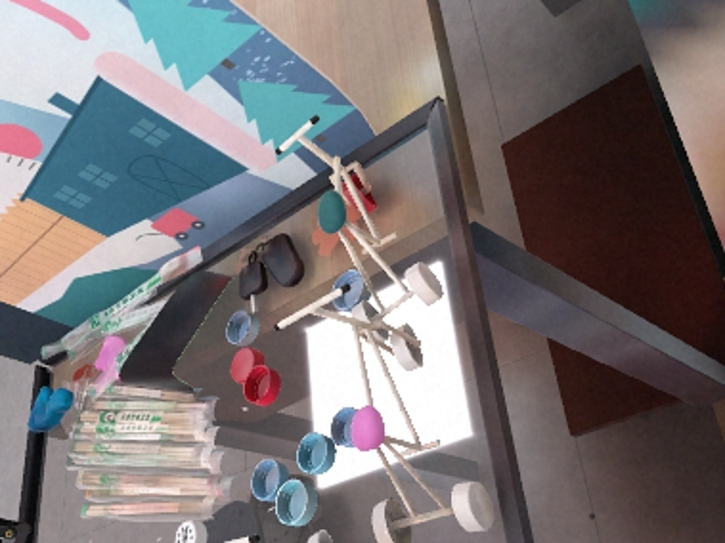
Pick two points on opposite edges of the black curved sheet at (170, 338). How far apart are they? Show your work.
True span ≈ 11.8 cm
Edge pixels: (154, 388), (193, 273)
Span in pixels = √((193 − 154)² + (388 − 273)²) = 121 px
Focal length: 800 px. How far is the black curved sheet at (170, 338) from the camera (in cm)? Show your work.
Distance from the camera = focal length × true span ÷ span in pixels = 800 × 11.8 ÷ 121 = 78.0 cm
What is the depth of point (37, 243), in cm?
77.8
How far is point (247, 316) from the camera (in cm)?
70.6
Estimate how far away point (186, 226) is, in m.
0.766
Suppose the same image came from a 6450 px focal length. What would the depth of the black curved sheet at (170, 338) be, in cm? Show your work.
Distance from the camera = focal length × true span ÷ span in pixels = 6450 × 11.8 ÷ 121 = 629.0 cm
